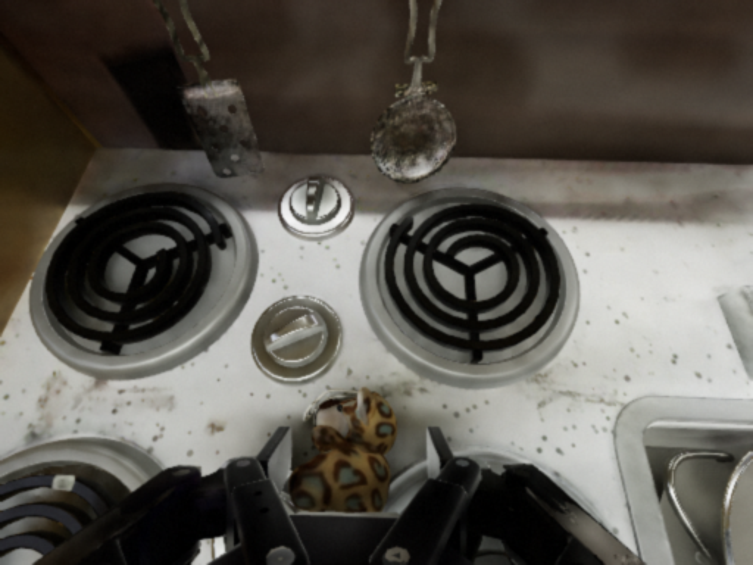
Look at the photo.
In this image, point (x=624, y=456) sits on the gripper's right.
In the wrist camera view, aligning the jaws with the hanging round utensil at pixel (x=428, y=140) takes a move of 36 millimetres right and 154 millimetres up.
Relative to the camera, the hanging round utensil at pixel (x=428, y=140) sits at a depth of 193 millimetres.
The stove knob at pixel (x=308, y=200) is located 147 millimetres from the end effector's fingertips.
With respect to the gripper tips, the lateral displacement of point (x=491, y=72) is 77 millimetres right.
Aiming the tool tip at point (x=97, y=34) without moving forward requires 149 millimetres left and 220 millimetres up.
